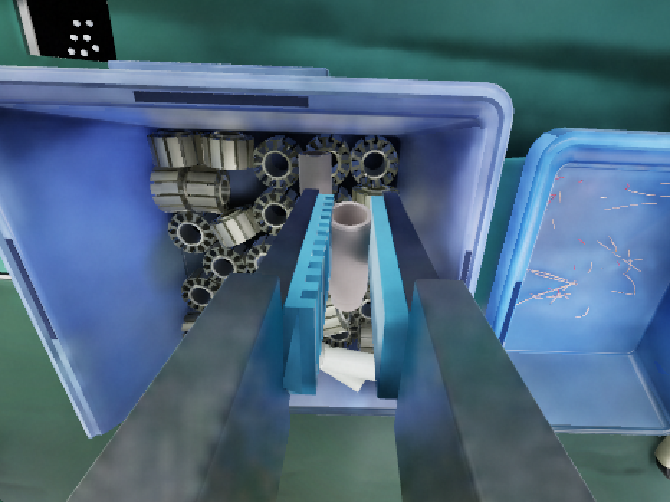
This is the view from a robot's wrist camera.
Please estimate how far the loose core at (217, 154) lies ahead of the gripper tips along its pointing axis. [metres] 0.035 meters
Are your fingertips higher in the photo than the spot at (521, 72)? no
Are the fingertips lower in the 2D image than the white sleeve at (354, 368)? no
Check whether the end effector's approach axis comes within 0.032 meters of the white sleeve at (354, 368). no
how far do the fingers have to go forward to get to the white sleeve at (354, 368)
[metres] 0.023 meters
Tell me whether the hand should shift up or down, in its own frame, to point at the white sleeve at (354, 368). down
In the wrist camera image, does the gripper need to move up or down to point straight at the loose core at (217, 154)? up
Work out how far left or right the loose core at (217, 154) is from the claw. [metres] 0.044 meters left
